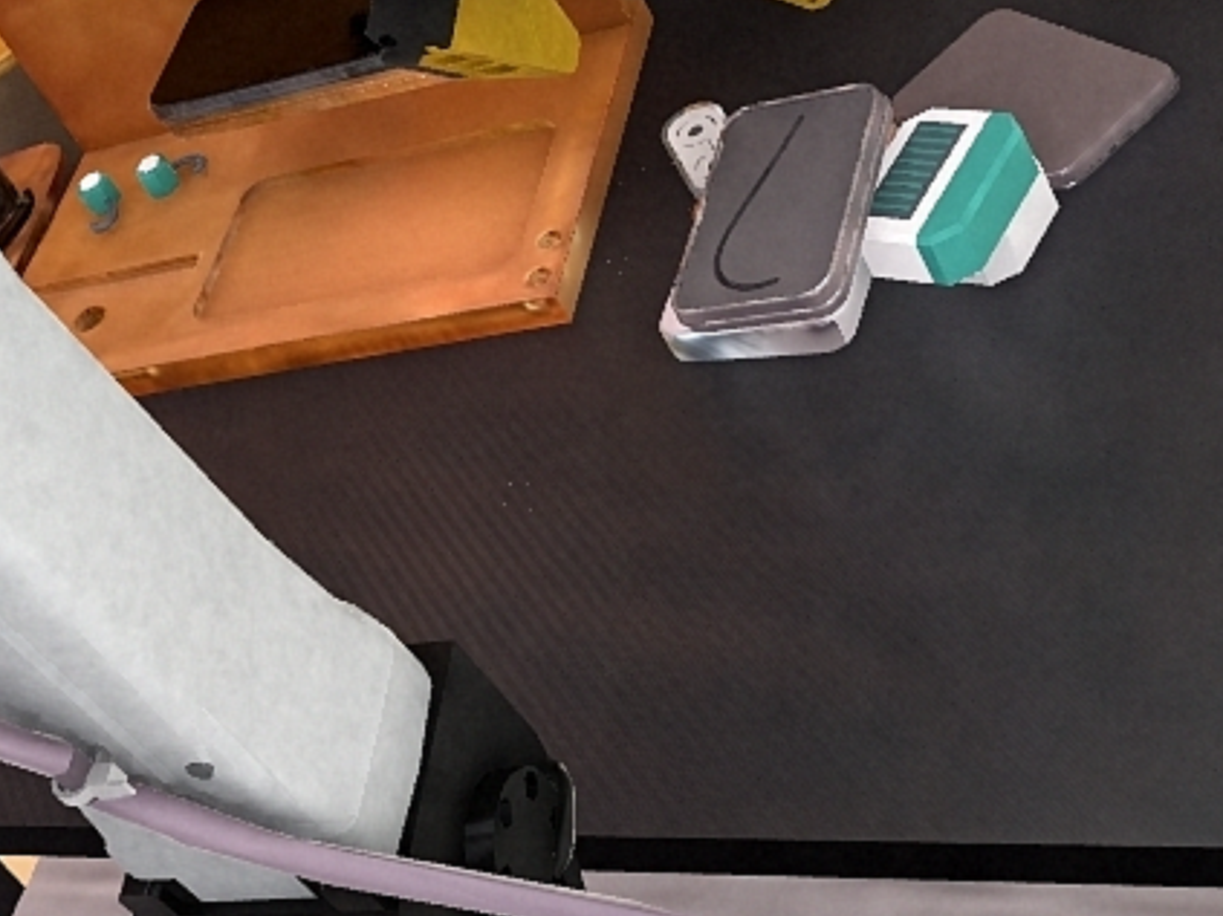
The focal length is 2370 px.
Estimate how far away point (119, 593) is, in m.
0.431
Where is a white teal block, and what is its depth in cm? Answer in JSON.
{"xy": [943, 166], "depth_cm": 74.1}
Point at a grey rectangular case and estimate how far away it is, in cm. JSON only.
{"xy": [767, 252], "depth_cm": 74.4}
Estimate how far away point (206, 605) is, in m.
0.453
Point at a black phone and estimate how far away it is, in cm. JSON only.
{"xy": [279, 36], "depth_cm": 92.5}
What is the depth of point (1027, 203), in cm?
75.0
